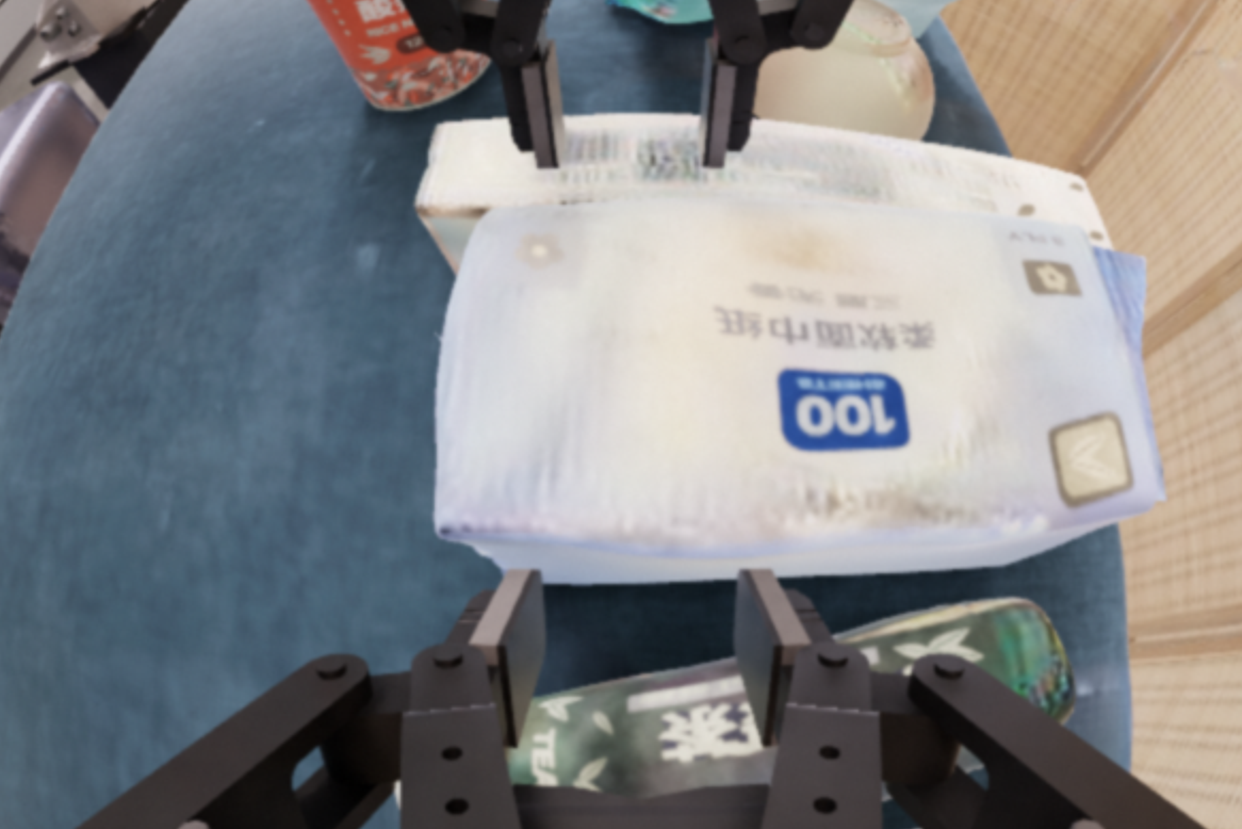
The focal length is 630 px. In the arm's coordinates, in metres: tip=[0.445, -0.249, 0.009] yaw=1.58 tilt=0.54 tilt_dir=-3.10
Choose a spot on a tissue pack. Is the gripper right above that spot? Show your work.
Tissue pack: pixel (838, 452)
Where the gripper would land: (644, 634)
Error right in the picture ≈ 0.049 m
Error up in the picture ≈ 0.041 m
Picture right, in the arm's axes = (cos(yaw), sin(yaw)) = (cos(1.58), sin(1.58)) = (-0.009, 1.000)
Picture up, in the arm's axes = (-sin(yaw), cos(yaw)) = (-1.000, -0.009)
Move = error right · picture right + error up · picture up = 0.049 · (-0.009, 1.000) + 0.041 · (-1.000, -0.009) = (-0.041, 0.049) m
New position = tip + move = (0.445, -0.249) + (-0.041, 0.049) = (0.404, -0.200) m
Distance to move = √((-0.041)² + 0.049²) = 0.064 m
Lined up (within 0.02 m)? 0.064 ≥ 0.02, so no
